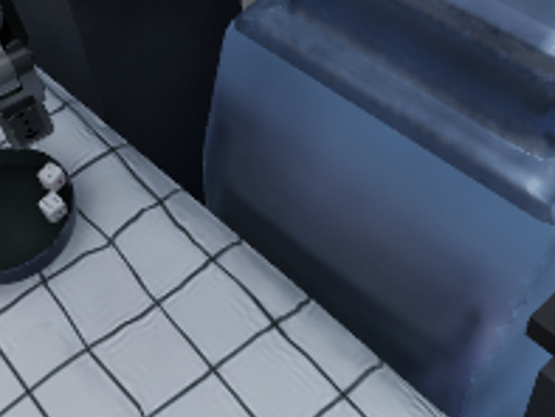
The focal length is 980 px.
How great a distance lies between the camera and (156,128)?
0.77 meters

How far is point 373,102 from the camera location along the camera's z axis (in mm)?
614

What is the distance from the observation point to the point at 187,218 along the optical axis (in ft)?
1.69

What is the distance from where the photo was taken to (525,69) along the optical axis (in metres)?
0.54

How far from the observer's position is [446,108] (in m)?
0.60

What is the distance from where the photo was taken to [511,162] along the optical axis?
0.58 m

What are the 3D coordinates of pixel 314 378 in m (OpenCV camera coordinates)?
(0.015, 0.078, 0.461)

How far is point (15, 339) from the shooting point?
1.579 ft

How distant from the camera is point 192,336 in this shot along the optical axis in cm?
47.7

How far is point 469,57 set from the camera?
56.4 centimetres
